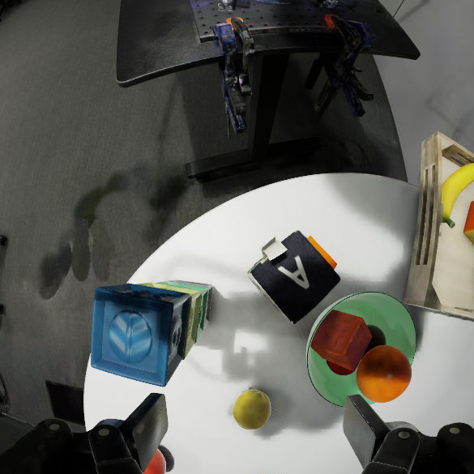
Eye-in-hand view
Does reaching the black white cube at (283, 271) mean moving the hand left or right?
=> Right, judging by the image.
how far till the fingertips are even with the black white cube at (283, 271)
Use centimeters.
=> 15.8 cm or so.
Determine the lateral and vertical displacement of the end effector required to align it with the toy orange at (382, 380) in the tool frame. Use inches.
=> It's 5.5 in right and 2.1 in down.
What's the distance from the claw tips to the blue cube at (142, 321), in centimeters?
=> It's 8.1 cm.
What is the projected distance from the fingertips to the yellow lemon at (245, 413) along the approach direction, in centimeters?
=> Estimated 18.7 cm.
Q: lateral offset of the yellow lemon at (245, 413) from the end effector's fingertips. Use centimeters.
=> 1.6 cm left, more or less.
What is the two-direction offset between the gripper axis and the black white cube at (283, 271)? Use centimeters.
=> Go 2.9 cm right and 6.9 cm up.
